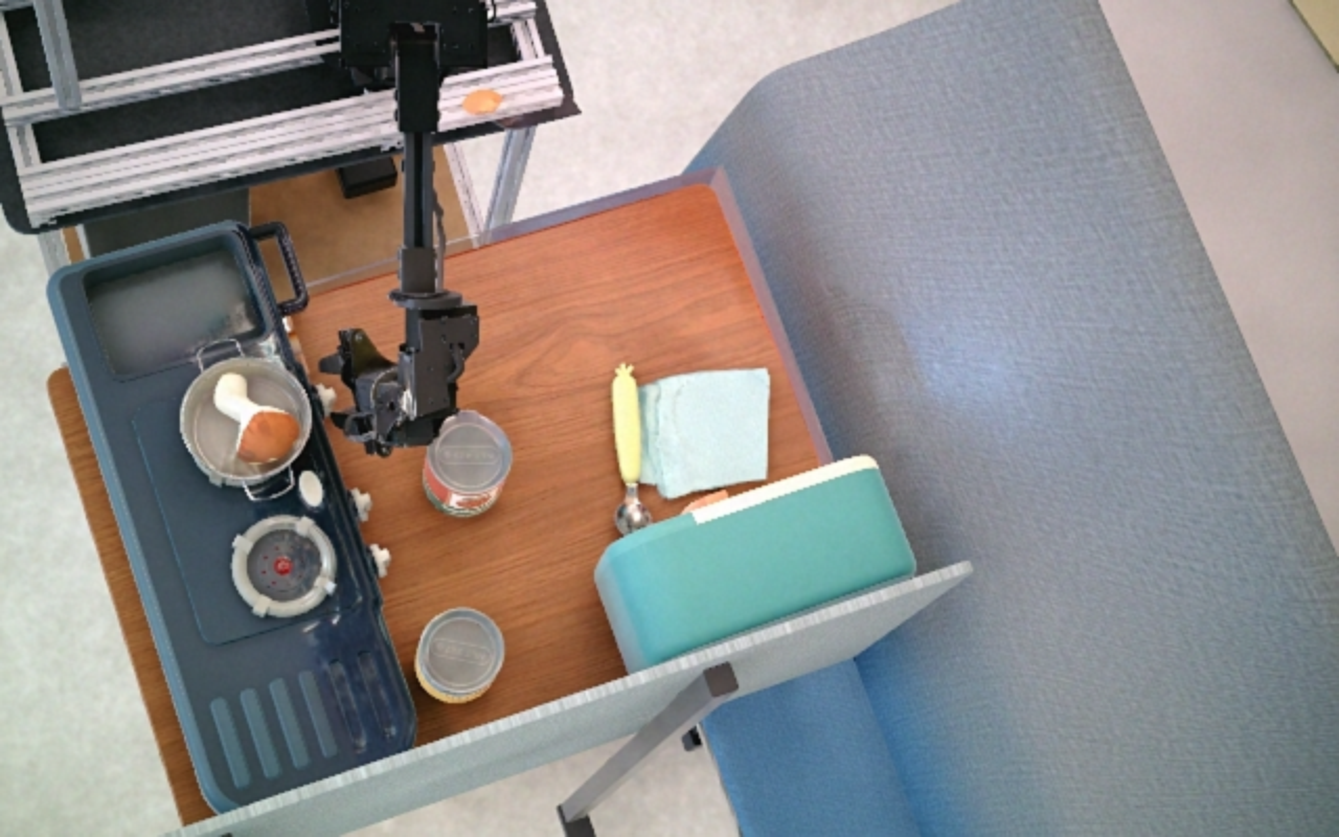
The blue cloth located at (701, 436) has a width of 0.11 meters.
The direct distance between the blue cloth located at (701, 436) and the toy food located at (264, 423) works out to 0.37 meters.
